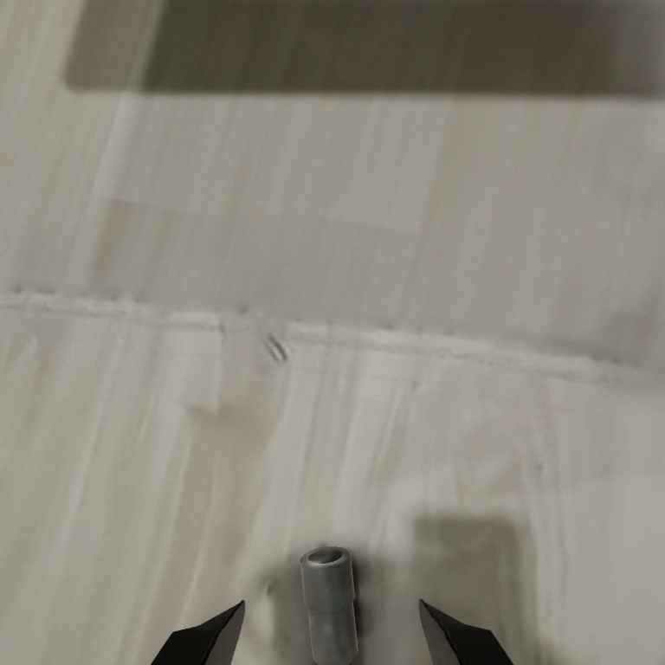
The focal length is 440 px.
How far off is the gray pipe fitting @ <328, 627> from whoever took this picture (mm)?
Approximately 187 mm.
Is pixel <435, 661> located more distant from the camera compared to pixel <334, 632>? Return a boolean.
False
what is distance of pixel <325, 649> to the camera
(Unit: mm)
It's roughly 187 mm from the lens.
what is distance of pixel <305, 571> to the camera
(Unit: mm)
The camera is 193 mm from pixel <305, 571>.
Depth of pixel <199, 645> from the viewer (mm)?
The depth is 103 mm.
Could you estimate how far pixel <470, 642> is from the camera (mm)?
I'd estimate 104 mm.
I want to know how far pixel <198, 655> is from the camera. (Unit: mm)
Somewhere near 99 mm.
